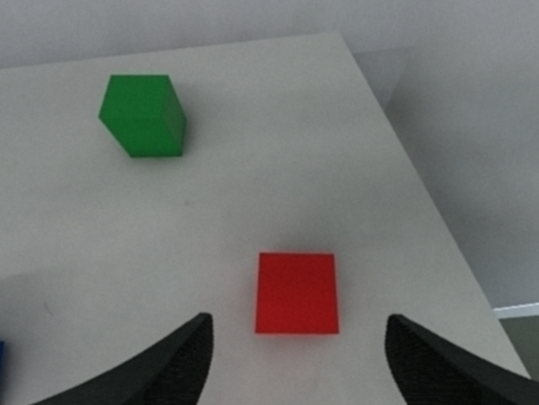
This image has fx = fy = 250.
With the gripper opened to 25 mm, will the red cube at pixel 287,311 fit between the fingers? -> no
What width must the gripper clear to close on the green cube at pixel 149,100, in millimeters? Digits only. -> 77
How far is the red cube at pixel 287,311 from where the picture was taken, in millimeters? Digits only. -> 149
